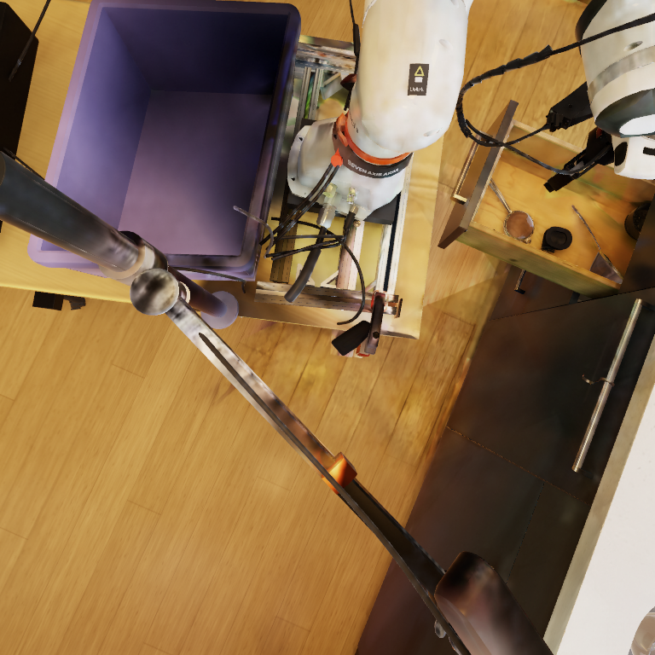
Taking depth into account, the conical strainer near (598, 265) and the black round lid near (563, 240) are ninety-five millimetres apart.
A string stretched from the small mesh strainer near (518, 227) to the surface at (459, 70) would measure six hundred thirty-nine millimetres.
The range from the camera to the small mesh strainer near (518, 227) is nine hundred thirty-five millimetres.
